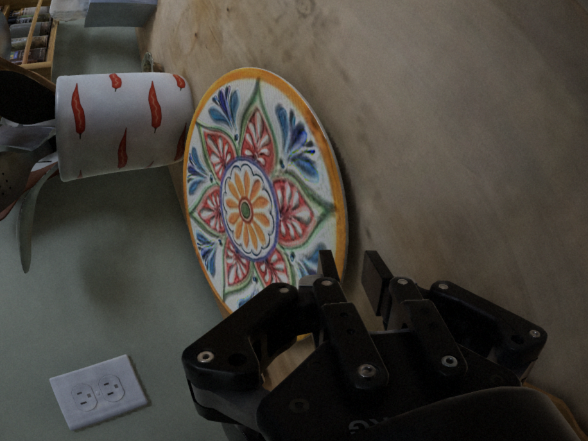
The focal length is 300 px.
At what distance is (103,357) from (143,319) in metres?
0.077

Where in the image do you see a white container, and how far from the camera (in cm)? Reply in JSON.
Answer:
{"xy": [87, 142], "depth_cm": 27.7}

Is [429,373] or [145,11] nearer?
[429,373]

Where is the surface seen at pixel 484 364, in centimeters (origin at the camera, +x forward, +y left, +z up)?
(7.7, -6.2, -4.6)

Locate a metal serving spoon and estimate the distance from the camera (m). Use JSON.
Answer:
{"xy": [27, 205], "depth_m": 0.251}

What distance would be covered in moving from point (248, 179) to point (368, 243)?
13.5 cm

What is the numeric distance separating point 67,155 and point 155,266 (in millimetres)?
195

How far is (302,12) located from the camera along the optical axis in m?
0.198

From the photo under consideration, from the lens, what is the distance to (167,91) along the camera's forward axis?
33.1cm

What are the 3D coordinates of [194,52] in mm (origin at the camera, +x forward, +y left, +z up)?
(339, 128, 220)

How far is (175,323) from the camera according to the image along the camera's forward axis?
14.68 inches

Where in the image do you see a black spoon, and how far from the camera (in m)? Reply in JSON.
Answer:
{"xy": [24, 97], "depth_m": 0.204}

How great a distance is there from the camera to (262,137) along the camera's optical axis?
25.1 cm

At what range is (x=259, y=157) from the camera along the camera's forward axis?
261 millimetres

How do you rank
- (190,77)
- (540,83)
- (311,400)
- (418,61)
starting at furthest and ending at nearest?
(190,77) → (418,61) → (540,83) → (311,400)

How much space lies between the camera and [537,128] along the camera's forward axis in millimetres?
106

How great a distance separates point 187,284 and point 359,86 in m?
0.349

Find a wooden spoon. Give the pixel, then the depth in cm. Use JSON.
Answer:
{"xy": [6, 62], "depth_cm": 20.3}

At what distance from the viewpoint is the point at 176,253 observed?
42.0cm

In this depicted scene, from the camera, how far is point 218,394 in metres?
0.076

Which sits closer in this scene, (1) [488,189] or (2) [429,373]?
(2) [429,373]

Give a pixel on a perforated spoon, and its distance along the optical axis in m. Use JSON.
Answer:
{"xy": [4, 184], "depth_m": 0.203}
